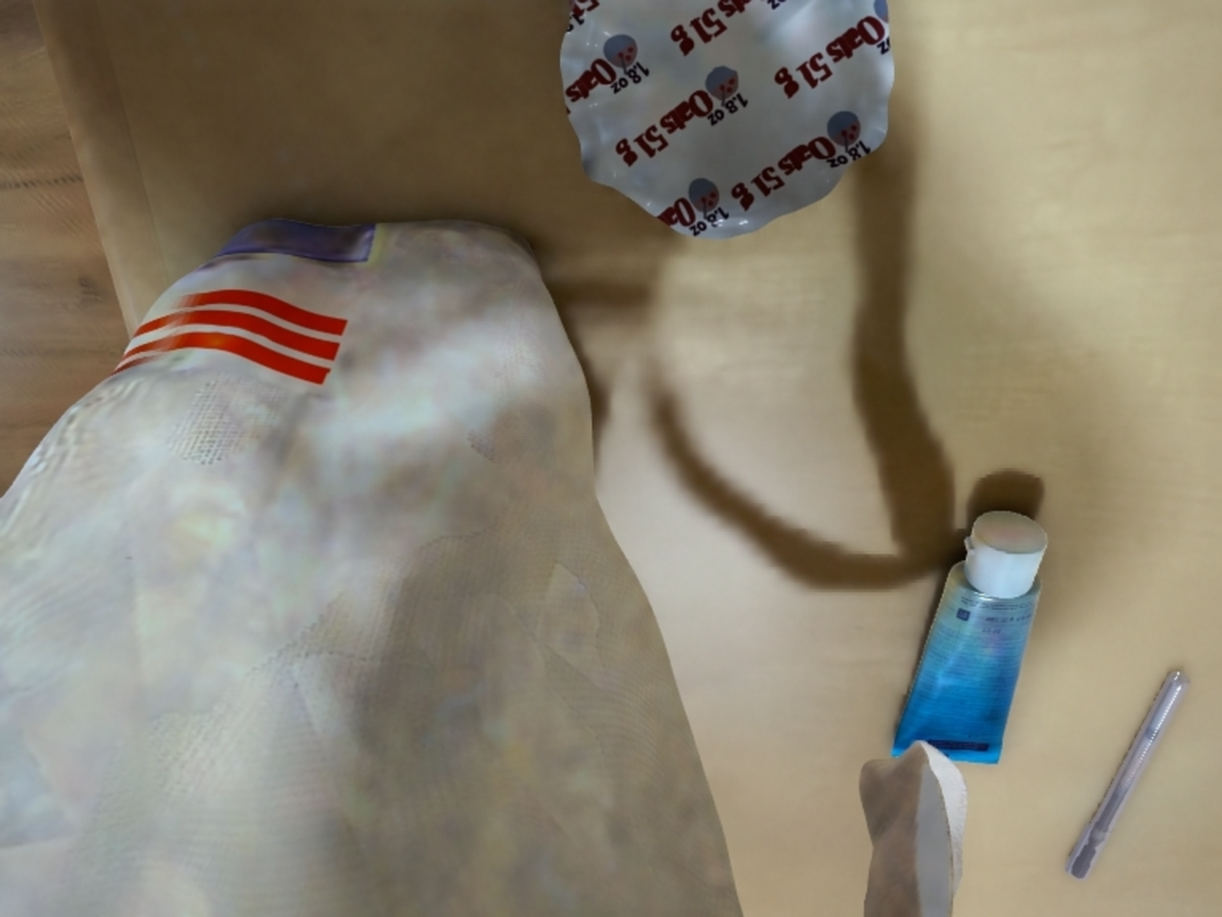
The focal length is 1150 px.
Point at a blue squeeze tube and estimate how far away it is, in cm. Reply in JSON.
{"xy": [980, 682], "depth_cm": 53.4}
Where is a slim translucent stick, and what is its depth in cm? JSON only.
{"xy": [1108, 807], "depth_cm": 58.3}
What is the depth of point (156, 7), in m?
0.421
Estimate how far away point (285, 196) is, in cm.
45.4
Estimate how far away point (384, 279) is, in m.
0.420
